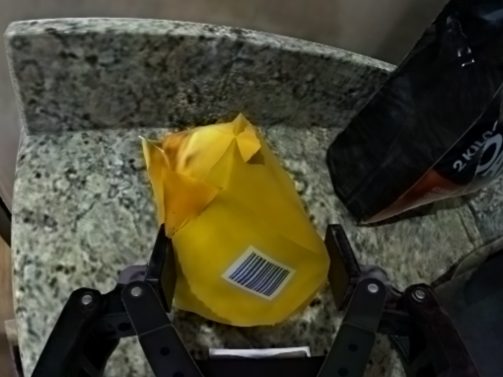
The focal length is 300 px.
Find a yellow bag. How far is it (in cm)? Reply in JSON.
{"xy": [262, 230], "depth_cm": 11.1}
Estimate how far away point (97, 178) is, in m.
0.228
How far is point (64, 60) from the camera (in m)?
0.179
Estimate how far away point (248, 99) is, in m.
0.282
